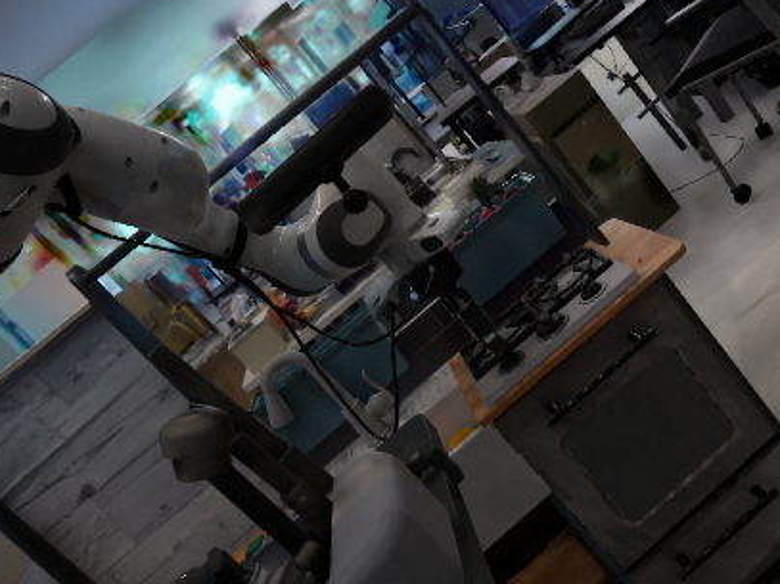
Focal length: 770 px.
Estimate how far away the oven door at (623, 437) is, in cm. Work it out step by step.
Real size ≈ 32.5 cm
Endpoints: (557, 496), (720, 352)
Size in pixels = √((720 - 557)² + (496 - 352)²) = 217 px
Depth = focal length × real size / size in pixels = 770 × 32.5 / 217 = 115.3 cm
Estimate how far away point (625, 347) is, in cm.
112.1
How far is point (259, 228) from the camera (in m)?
0.672
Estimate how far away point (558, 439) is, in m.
1.125
